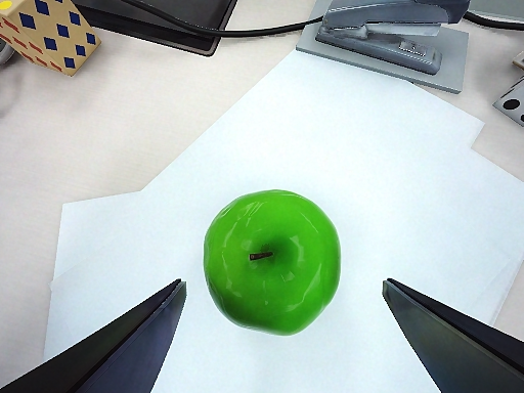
[INFO] fingertip line-up move for the white paper sheets located at (77, 225): left: 16.5 centimetres, then up: 0.3 centimetres
[INFO] claw alignment to the flat grey slab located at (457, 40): right: 21.5 centimetres, then up: 18.9 centimetres
[INFO] sideways offset of the black cable located at (301, 26) from fingertips: right: 3.9 centimetres
[INFO] side offset from the fingertips to pixel (413, 250): right: 11.7 centimetres
[INFO] jaw tip to pixel (504, 106) distance: 29.1 centimetres
